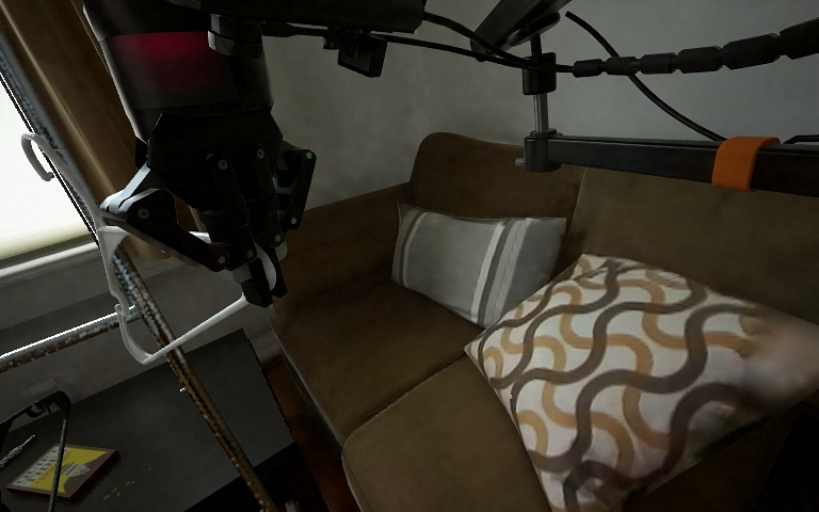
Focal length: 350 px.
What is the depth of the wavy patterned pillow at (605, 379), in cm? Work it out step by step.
Physical span: about 45.6 cm
Edges: (519, 433), (741, 296)
Apparent span = sqrt((741 - 519)^2 + (433 - 296)^2) = 261 px
Distance from the camera = focal length * physical span / apparent span = 350 * 45.6 / 261 = 61.1 cm
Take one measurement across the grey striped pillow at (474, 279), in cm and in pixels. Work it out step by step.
Physical span: about 32.1 cm
Edges: (471, 321), (480, 218)
Apparent span = sqrt((480 - 471)^2 + (321 - 218)^2) = 103 px
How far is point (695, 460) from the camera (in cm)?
49.9
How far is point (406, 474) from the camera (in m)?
0.641
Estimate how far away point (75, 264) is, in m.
1.139
